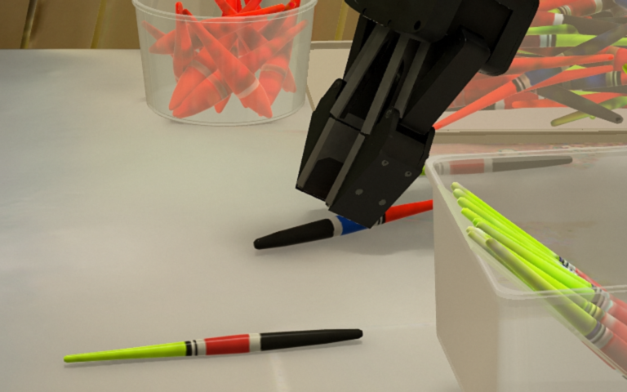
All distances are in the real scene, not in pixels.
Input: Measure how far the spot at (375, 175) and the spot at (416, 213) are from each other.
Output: 6.4 centimetres
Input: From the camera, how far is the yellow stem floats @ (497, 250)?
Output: 77.4 centimetres
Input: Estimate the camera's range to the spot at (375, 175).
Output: 99.1 centimetres
